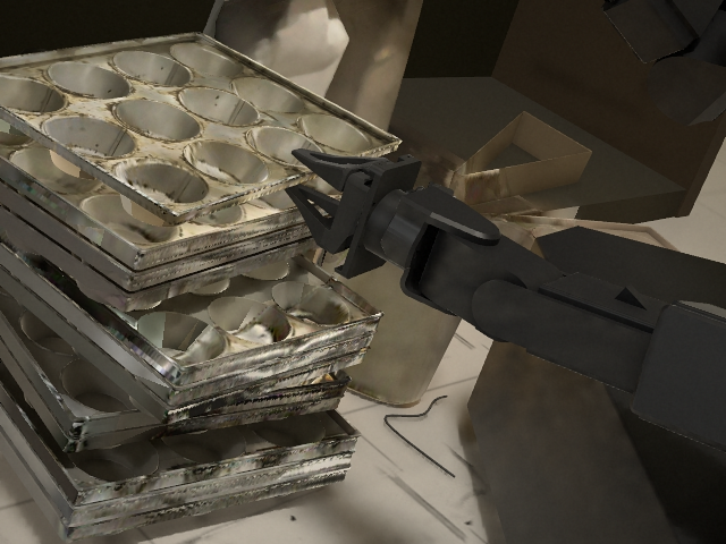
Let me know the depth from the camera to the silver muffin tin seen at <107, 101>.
1.13 metres
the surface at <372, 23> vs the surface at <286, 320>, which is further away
the surface at <372, 23>
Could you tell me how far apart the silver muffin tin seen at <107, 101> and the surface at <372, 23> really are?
0.53 metres
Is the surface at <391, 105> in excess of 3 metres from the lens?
nope
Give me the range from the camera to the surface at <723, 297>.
1.32 metres
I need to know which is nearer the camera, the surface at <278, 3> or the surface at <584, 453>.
the surface at <584, 453>
